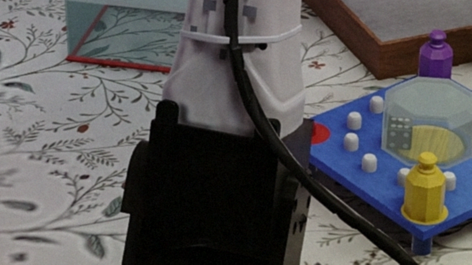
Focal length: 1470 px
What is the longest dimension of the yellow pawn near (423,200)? 4 cm
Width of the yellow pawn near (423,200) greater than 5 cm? Nope
